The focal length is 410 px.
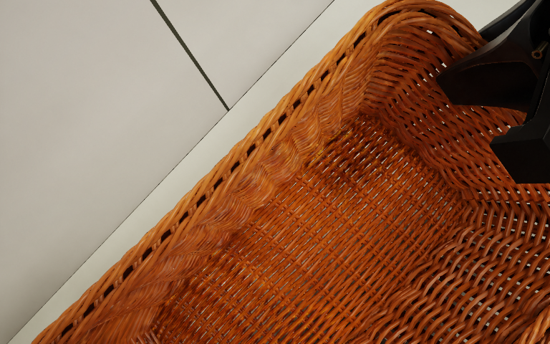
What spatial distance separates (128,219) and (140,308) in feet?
0.696

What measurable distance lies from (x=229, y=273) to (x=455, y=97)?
183 mm

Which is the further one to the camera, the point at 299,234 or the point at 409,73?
the point at 299,234

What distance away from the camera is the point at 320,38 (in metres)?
0.488

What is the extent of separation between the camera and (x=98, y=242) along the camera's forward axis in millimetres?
440

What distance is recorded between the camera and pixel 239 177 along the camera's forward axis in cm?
20.0

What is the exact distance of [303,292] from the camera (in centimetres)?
28.6

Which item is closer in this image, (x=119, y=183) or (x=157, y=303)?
(x=157, y=303)

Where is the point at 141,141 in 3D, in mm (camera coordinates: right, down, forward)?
(-138, -32, 420)

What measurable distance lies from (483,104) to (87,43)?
0.304 m

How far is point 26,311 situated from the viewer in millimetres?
417

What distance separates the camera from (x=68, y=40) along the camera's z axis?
32.9cm

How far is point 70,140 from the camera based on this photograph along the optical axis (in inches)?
14.49

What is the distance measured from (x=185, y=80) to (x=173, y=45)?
0.039 m

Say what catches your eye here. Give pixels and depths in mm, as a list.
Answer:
- brown wicker basket [293, 132]: 230 mm

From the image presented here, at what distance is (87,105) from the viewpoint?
364mm

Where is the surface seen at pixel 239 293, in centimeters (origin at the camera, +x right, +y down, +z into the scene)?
(-2.5, 8.4, 28.0)

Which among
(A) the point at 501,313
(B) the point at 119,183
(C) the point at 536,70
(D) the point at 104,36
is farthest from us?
(B) the point at 119,183
